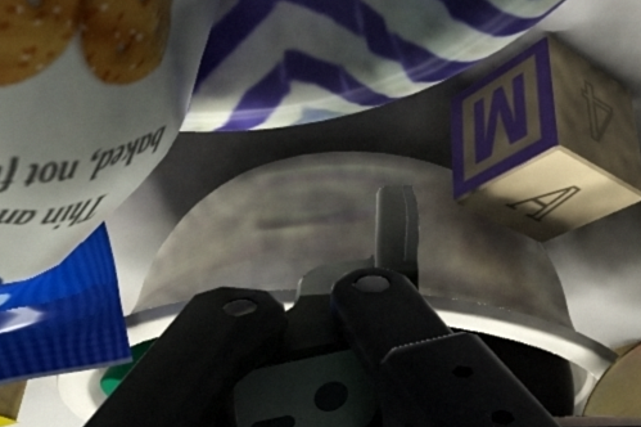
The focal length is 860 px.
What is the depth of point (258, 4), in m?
0.152
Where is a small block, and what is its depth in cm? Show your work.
Location: (515, 127)
Opposite edges: (452, 179), (631, 102)
Span in pixels = √((631 − 452)² + (179 − 102)²) = 195 px
True span ≈ 4.6 cm
Depth = focal length × true span ÷ span in pixels = 860 × 4.6 ÷ 195 = 20.3 cm
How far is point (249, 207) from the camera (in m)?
0.206
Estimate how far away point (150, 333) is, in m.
0.185
